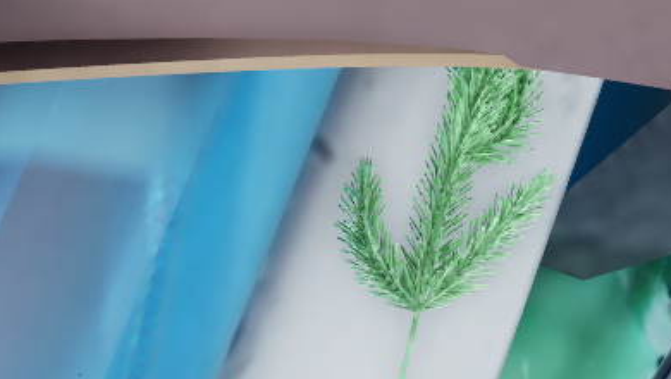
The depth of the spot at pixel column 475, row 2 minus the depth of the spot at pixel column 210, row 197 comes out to -10 centimetres.
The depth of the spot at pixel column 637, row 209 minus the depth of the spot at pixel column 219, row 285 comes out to 25 centimetres.
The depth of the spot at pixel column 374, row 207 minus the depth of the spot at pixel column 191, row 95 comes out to 8 centimetres.
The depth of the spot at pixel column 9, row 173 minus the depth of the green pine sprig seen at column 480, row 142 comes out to -11 centimetres.
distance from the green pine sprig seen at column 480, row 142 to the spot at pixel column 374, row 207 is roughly 6 centimetres
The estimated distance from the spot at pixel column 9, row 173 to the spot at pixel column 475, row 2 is 13 centimetres.
